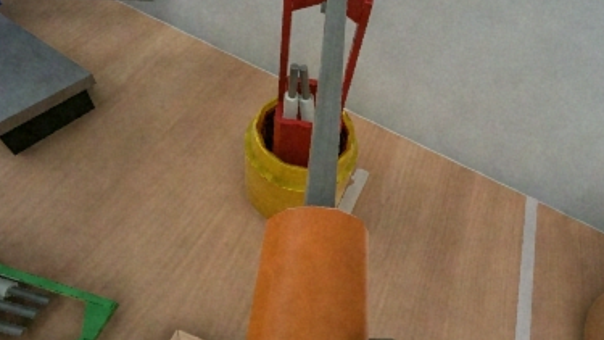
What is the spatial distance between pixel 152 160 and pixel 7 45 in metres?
0.126

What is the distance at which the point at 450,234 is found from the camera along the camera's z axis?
293mm

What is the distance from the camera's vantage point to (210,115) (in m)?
0.335

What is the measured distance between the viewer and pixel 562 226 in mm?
307

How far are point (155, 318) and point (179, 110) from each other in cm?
16.8

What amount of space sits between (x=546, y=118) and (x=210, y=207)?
10.71 inches

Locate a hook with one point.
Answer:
(287, 319)

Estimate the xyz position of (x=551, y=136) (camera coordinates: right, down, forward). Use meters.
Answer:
(0.208, -0.028, 0.263)

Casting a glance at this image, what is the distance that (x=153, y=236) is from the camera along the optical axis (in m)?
0.274

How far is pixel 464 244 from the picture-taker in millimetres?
289

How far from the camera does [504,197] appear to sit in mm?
319

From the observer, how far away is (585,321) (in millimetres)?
262

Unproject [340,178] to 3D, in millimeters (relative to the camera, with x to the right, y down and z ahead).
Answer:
(29, 5, 245)

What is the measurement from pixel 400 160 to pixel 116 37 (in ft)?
0.966

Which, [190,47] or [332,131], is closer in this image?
[332,131]

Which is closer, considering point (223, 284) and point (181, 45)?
point (223, 284)

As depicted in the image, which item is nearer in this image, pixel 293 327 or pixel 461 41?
pixel 293 327

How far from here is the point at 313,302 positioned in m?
0.057
